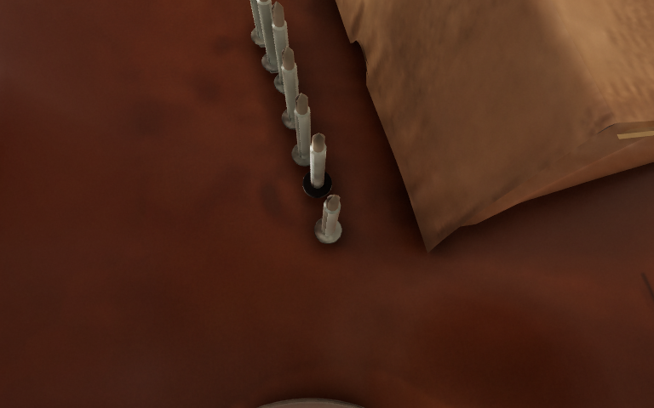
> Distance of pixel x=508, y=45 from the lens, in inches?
Approximately 3.9 in.
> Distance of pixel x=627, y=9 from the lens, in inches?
Approximately 3.5 in.
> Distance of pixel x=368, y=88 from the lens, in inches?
Approximately 7.8 in.
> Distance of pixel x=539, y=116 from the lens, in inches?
Approximately 3.7 in.
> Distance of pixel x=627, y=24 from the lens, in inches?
Approximately 3.4 in.
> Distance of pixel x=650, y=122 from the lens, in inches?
Approximately 3.1 in.
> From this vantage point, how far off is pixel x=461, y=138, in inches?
Maybe 5.0 in.
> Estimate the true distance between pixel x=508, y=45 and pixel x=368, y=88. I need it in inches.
About 4.1 in.
